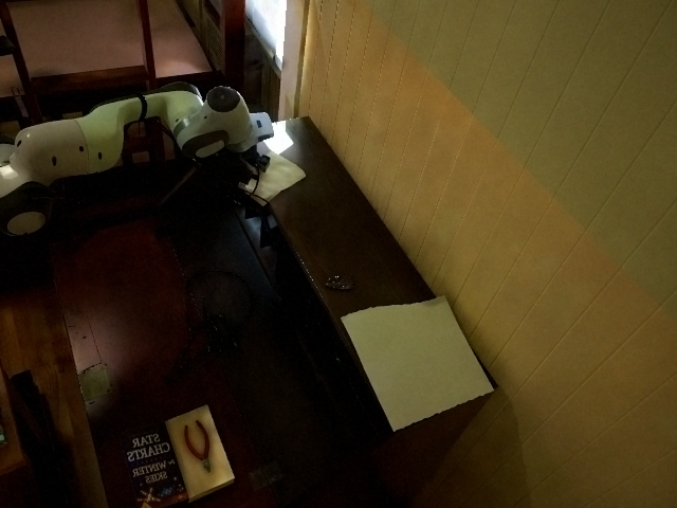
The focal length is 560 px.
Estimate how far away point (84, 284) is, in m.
1.575
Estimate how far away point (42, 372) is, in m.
2.229
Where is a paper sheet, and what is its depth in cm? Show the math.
Position in the image: (434, 356)
Opposite edges: (394, 304), (443, 410)
Span in the image = sqrt((443 - 394)^2 + (410 - 304)^2) = 117 px
Real span: about 27.3 cm
Depth = focal length * real span / span in the image = 560 * 27.3 / 117 = 130.7 cm
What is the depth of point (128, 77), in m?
1.830
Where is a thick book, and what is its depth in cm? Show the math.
Position in the image: (150, 467)
Opposite edges: (129, 475), (223, 446)
Span in the image = sqrt((223 - 129)^2 + (475 - 446)^2) = 98 px
Real span: about 20.8 cm
Depth = focal length * real span / span in the image = 560 * 20.8 / 98 = 118.9 cm
